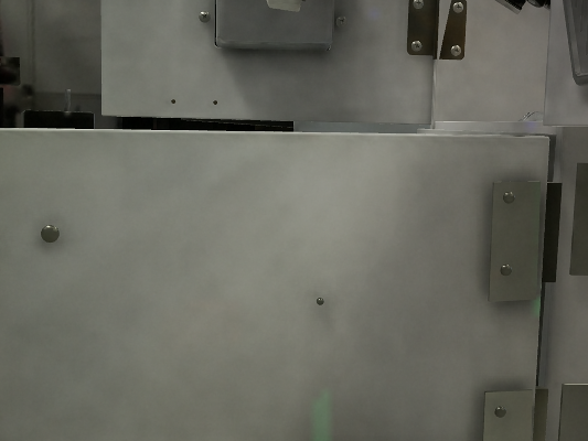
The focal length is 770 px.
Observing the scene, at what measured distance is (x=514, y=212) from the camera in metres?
0.320

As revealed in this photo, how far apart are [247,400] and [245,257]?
0.061m

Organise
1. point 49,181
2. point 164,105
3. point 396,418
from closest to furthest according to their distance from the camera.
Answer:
point 49,181, point 396,418, point 164,105

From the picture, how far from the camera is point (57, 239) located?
1.021ft

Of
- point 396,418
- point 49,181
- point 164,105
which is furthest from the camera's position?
point 164,105

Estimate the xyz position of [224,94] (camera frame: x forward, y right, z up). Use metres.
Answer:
(0.572, -0.051, 0.093)

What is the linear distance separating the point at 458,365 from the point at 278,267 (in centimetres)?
9.0

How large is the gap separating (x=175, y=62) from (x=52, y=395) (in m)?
0.311

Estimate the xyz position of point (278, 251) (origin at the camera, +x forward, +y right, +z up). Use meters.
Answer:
(0.319, -0.006, -0.013)

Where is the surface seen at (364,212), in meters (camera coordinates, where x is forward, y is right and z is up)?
(0.320, 0.029, 0.003)

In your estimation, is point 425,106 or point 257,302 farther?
point 425,106

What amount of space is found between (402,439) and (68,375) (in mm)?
144

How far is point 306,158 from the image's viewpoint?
1.035 ft

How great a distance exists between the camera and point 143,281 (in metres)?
0.316

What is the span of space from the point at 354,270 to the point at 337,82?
0.283m

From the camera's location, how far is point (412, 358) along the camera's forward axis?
0.330 m

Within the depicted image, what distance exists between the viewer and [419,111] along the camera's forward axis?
0.584 meters

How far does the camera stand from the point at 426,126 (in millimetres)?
700

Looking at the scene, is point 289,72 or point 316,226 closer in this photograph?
point 316,226

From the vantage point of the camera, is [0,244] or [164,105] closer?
[0,244]

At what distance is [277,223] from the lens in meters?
0.318

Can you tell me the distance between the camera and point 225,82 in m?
0.571

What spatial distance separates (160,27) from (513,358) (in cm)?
36.0
